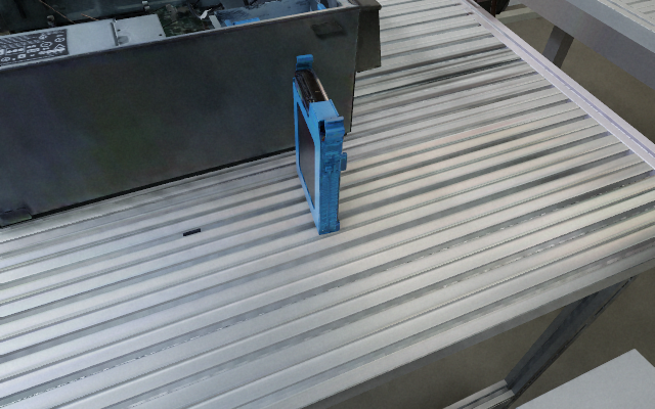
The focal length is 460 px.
1. Out of the spot at pixel (x=651, y=358) and the spot at pixel (x=271, y=40), which is closer in? Format: JSON
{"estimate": "spot at pixel (x=271, y=40)"}
2. How far apart are the disk seen at (x=324, y=148) and the spot at pixel (x=558, y=279) in real space, point to point (inches)? Round it. Format: JSON
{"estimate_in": 11}
3. The spot at pixel (x=257, y=190) — depth (inches)? Round it. Format: JSON
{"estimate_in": 21}
4. What distance is there between the spot at pixel (x=111, y=3) and the spot at pixel (x=651, y=358) (inches)? Round it. Format: JSON
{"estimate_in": 62}
5. Quick one: depth of the spot at pixel (x=41, y=379) (inches)? Round it. Format: JSON
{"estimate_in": 15}
6. Give me the range from the camera to the disk seen at (x=324, y=148). (Unit: inches) Round it. Format: JSON
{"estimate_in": 16}
7. Depth estimate for the spot at pixel (x=344, y=364), please. (Unit: inches) Round it. Format: JSON
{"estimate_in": 16}
8. Which is further off, the spot at pixel (x=111, y=3) or the spot at pixel (x=558, y=279)? Format: JSON
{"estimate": "spot at pixel (x=111, y=3)"}
